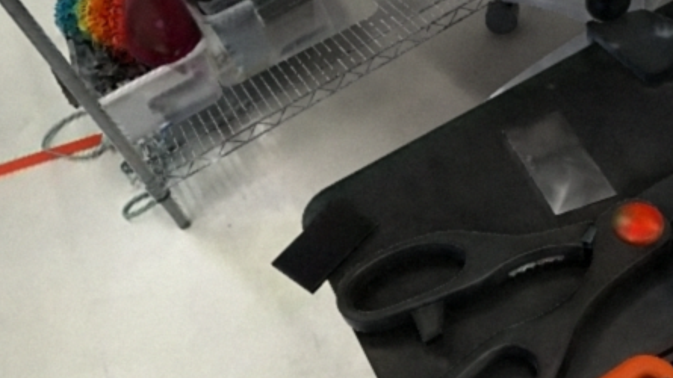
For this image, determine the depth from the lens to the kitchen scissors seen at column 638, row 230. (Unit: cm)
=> roughly 22.5 centimetres
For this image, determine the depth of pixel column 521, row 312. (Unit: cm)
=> roughly 23.6 centimetres
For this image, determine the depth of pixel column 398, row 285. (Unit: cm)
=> roughly 26.1 centimetres
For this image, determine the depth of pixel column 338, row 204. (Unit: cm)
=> roughly 29.5 centimetres
